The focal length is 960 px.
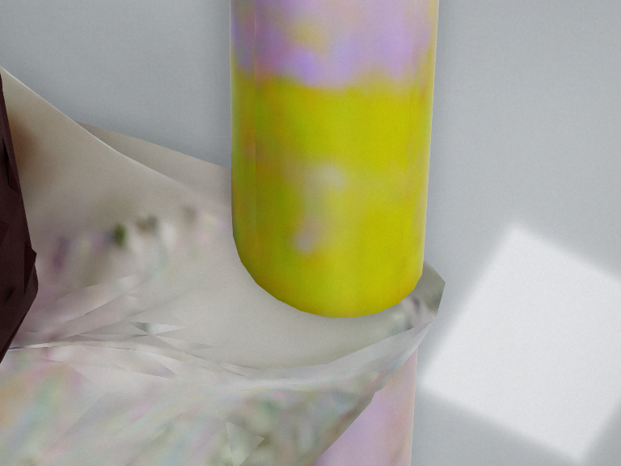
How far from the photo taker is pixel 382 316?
0.15m

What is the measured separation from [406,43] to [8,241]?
0.253 ft

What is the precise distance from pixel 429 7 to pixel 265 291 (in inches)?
1.92

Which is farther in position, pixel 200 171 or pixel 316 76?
pixel 200 171

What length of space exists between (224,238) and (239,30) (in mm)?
33

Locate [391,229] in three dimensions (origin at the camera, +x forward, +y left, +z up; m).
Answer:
(0.144, -0.012, 0.001)

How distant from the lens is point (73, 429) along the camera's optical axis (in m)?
0.13

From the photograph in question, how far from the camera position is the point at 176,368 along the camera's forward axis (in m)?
0.14

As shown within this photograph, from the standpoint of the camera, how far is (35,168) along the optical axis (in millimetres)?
143

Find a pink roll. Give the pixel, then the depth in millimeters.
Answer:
(301,136), 137 millimeters

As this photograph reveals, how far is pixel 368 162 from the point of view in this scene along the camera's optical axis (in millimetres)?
138

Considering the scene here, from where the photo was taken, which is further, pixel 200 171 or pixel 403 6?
pixel 200 171

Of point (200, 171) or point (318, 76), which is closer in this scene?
point (318, 76)

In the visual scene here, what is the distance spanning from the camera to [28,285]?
79mm

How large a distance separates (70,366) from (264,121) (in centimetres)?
4.3

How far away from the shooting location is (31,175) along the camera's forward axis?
0.14 m

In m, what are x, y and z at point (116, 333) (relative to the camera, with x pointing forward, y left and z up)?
(0.140, 0.028, -0.014)

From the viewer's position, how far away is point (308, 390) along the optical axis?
147 millimetres
